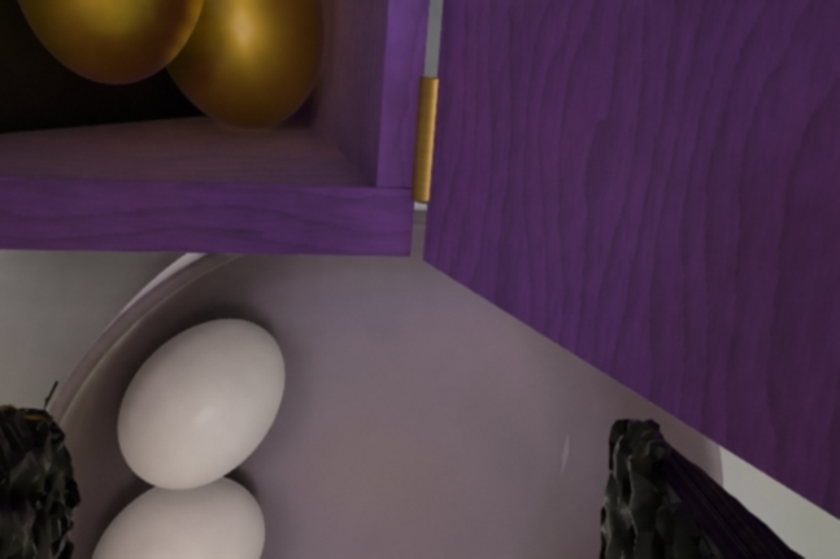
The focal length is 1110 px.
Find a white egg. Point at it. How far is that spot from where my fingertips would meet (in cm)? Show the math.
Where the fingertips would meet: pixel (331, 472), depth ≈ 10.0 cm
White egg: pixel (183, 391), depth ≈ 32.8 cm
Forward = object depth - fingertip depth = 32.8 - 10.0 = 22.8 cm
Right of the fingertips ≈ -4.6 cm
Down from the fingertips ≈ 1.6 cm
Straight-line distance = √(forward² + right² + down²) = √(22.8² + (-4.6)² + 1.6²) = 23.3 cm
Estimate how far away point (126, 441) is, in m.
0.336
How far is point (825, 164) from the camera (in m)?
0.118
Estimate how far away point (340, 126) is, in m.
0.260
